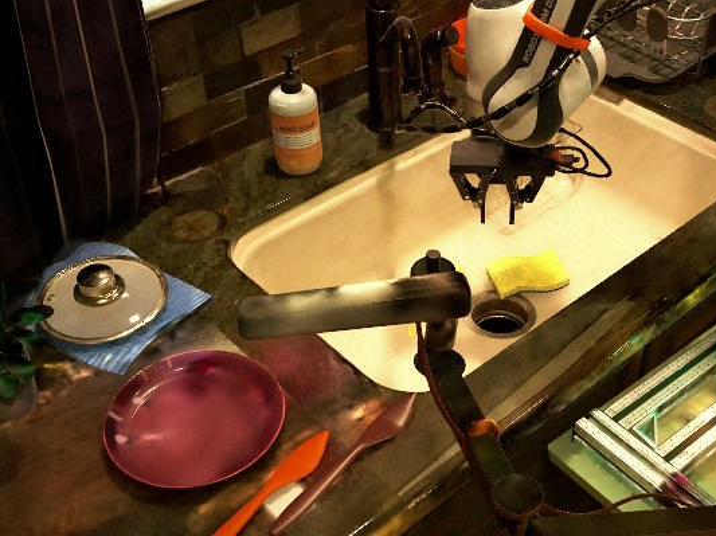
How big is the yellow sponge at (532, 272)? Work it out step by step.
True size: about 12.0 cm
Edge pixels: (490, 280), (564, 267)
Size in the image = sqrt((564 - 490)^2 + (280 - 267)^2) = 75 px
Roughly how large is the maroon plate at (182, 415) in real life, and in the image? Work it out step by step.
True size: about 18.9 cm
Edge pixels: (104, 419), (283, 419)
Size in the image = 283 - 104 = 179 px
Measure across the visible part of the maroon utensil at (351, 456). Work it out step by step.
True size: about 21.4 cm
Edge pixels: (268, 531), (416, 399)
Size in the image = sqrt((416 - 268)^2 + (531 - 399)^2) = 198 px
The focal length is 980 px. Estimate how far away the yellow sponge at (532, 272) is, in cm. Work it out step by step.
Depth = focal length * true size / size in the image = 980 * 12.0 / 75 = 156.8 cm
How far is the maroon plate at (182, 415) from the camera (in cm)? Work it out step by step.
Depth = focal length * true size / size in the image = 980 * 18.9 / 179 = 103.5 cm
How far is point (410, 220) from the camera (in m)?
1.550
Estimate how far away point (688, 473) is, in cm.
110.7
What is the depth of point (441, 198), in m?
1.580
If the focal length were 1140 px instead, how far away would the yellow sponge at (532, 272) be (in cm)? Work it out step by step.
Depth = focal length * true size / size in the image = 1140 * 12.0 / 75 = 182.4 cm
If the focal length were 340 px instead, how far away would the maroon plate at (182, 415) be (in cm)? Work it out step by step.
Depth = focal length * true size / size in the image = 340 * 18.9 / 179 = 35.9 cm
